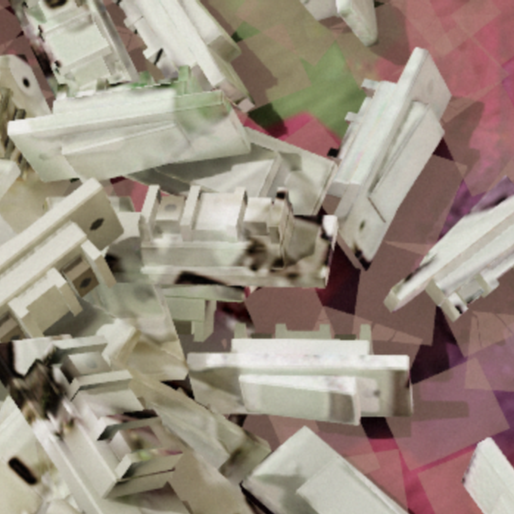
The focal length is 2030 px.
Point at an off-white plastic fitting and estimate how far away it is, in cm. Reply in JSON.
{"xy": [206, 236], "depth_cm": 48.7}
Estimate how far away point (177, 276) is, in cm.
49.1
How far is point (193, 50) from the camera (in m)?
0.535
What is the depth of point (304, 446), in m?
0.505
